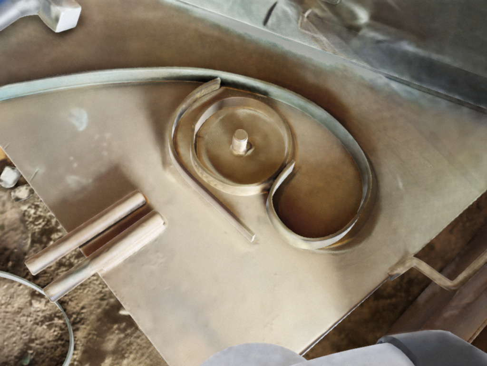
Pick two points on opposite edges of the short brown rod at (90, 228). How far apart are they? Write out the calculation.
Actual size ≈ 12.4 cm
Edge pixels: (28, 268), (143, 195)
Apparent size = sqrt((143 - 28)^2 + (268 - 195)^2) = 136 px
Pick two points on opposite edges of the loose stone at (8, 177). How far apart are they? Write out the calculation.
Actual size ≈ 3.5 cm
Edge pixels: (3, 186), (15, 167)
Apparent size = sqrt((15 - 3)^2 + (186 - 167)^2) = 22 px
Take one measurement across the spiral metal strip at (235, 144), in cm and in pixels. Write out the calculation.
Actual size ≈ 10.0 cm
Edge pixels: (190, 139), (290, 150)
Apparent size = sqrt((290 - 190)^2 + (150 - 139)^2) = 101 px
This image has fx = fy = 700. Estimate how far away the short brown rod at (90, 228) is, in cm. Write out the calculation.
Depth = focal length * actual size / apparent size = 700 * 12.4 / 136 = 63.8 cm
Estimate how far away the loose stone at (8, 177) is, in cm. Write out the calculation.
Depth = focal length * actual size / apparent size = 700 * 3.5 / 22 = 111.4 cm
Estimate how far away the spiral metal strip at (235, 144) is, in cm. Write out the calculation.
Depth = focal length * actual size / apparent size = 700 * 10.0 / 101 = 69.3 cm
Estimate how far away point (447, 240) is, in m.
1.114
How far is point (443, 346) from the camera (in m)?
0.307
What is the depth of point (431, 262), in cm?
109.7
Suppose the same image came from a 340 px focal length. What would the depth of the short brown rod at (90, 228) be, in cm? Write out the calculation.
Depth = focal length * actual size / apparent size = 340 * 12.4 / 136 = 31.0 cm
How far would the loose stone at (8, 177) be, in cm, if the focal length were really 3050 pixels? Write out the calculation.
Depth = focal length * actual size / apparent size = 3050 * 3.5 / 22 = 485.2 cm
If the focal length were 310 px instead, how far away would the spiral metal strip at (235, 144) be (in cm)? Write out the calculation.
Depth = focal length * actual size / apparent size = 310 * 10.0 / 101 = 30.7 cm
